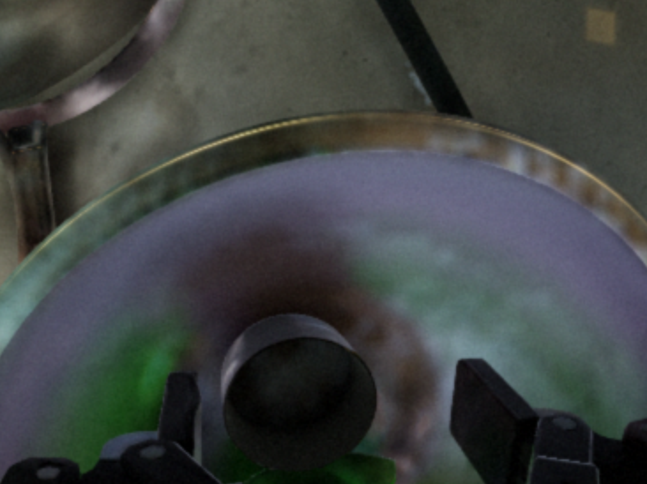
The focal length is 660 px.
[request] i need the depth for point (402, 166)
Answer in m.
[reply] Its depth is about 0.145 metres.
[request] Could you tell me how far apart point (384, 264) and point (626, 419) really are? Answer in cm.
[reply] It comes to 8.5 centimetres.
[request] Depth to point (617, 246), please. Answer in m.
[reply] Close to 0.136 metres.
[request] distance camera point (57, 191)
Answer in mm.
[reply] 181 millimetres.
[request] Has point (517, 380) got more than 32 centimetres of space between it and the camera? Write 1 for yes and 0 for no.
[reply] 0
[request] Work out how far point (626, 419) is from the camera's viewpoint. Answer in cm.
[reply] 17.3 centimetres or so.
